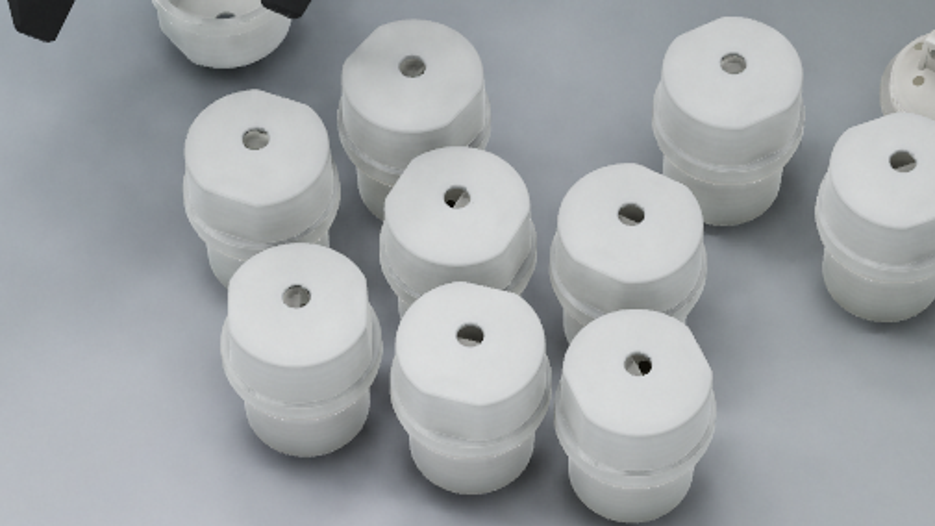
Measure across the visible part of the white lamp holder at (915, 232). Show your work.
Real size ≈ 5.4 cm
Edges: (890, 281), (897, 113)
Apparent size = sqrt((897 - 890)^2 + (281 - 113)^2) = 168 px
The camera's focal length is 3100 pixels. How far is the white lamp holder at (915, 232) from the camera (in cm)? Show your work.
Depth = focal length * real size / apparent size = 3100 * 5.4 / 168 = 99.6 cm
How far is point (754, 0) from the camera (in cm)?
109.5
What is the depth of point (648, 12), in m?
1.091
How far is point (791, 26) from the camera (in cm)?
109.0
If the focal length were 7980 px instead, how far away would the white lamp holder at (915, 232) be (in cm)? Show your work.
Depth = focal length * real size / apparent size = 7980 * 5.4 / 168 = 256.5 cm
